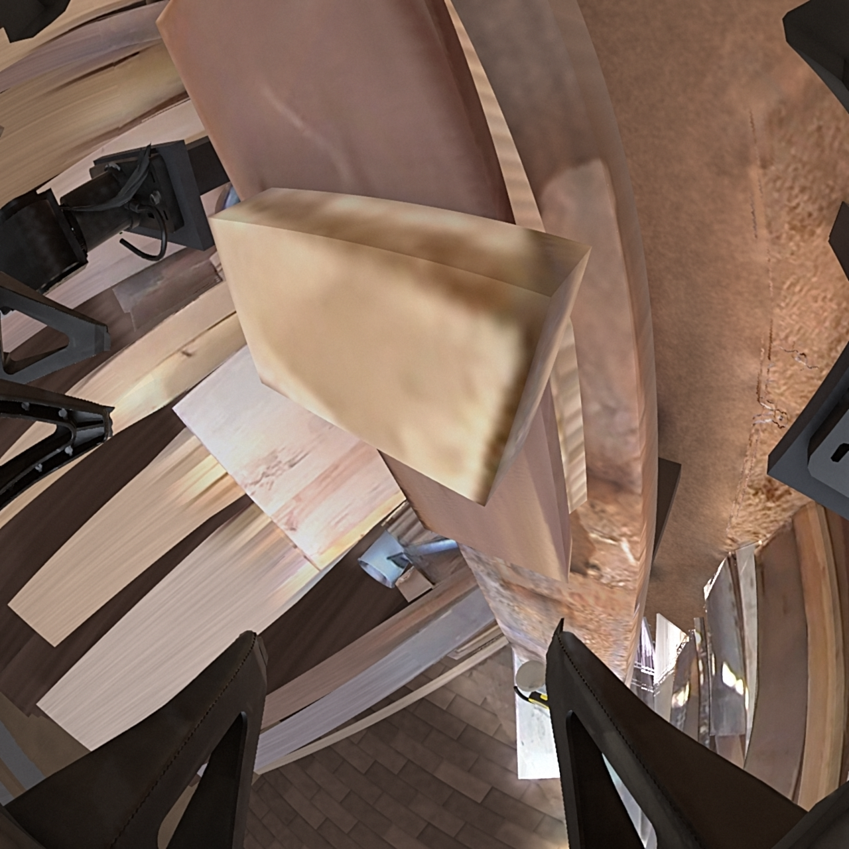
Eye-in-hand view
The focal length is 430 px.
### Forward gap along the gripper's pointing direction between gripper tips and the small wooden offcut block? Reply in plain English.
Estimated 81 millimeters.

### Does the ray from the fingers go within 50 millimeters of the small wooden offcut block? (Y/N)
N

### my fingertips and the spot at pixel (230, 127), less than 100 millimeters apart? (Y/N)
N

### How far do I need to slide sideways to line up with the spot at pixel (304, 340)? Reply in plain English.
Roughly 41 millimeters to the left.

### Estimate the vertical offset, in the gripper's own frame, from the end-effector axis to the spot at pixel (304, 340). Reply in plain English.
The gripper should go 51 millimeters up.

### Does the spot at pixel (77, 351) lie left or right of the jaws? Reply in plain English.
Pretty sure it's left.

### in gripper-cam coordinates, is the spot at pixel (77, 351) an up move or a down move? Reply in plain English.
That's a move up.

